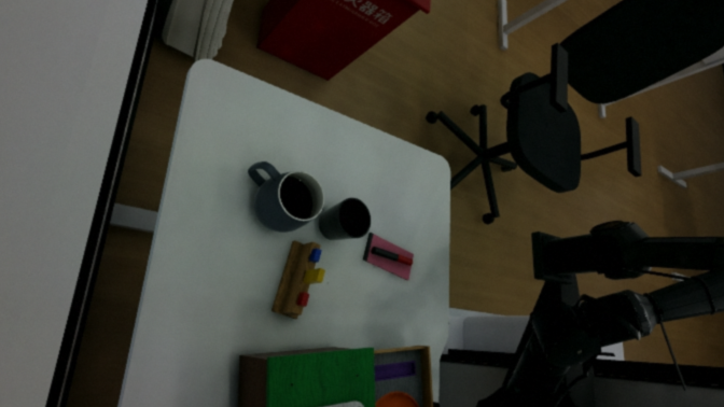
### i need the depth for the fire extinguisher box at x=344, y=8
56.3 in

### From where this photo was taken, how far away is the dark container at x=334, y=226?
29.2 in

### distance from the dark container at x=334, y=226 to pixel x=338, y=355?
8.3 in

